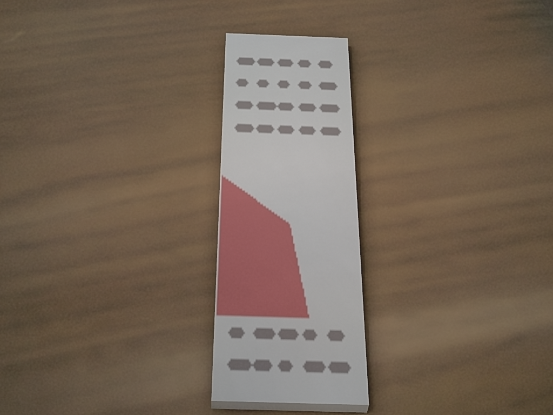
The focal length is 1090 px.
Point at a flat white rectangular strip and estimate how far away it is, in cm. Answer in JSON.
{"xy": [277, 159], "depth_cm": 30.1}
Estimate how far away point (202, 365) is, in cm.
26.5
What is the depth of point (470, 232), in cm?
29.5
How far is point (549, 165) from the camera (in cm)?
31.1
